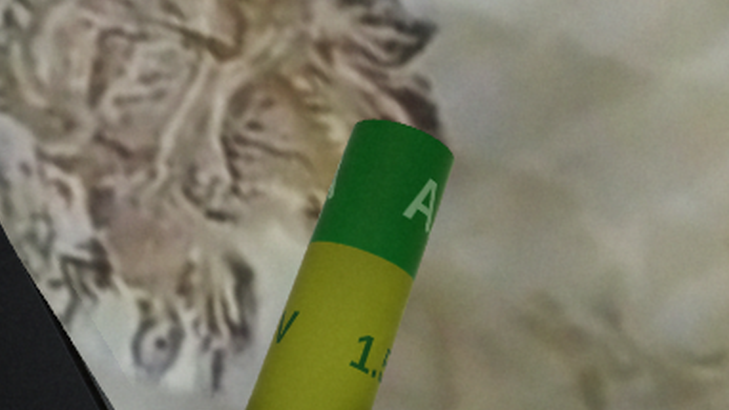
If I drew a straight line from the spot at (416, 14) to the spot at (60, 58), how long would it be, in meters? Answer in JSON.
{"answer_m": 0.079}

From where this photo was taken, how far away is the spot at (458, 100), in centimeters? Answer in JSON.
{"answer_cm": 20.8}

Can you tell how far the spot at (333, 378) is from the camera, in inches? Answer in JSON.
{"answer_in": 4.2}

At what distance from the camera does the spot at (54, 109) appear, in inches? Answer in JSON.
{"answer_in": 8.2}

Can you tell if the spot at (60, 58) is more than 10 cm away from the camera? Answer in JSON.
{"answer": true}

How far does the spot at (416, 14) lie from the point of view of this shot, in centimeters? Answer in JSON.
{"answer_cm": 20.8}

